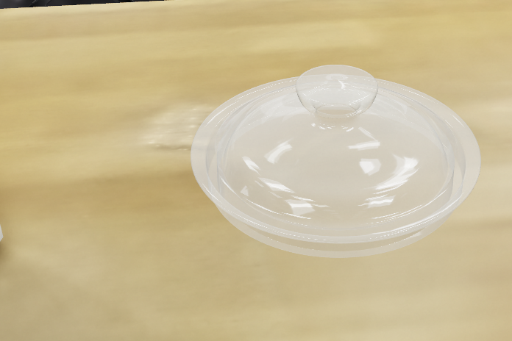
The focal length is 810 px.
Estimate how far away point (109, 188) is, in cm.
26.1
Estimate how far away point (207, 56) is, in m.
0.340
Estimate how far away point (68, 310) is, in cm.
21.4
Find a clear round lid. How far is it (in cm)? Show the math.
Location: (329, 192)
Endpoints: (300, 254), (367, 72)
Span in pixels = √((367 − 300)² + (254 − 72)²) = 194 px
Real span ≈ 6.0 cm
Depth = focal length × real span ÷ span in pixels = 810 × 6.0 ÷ 194 = 25.1 cm
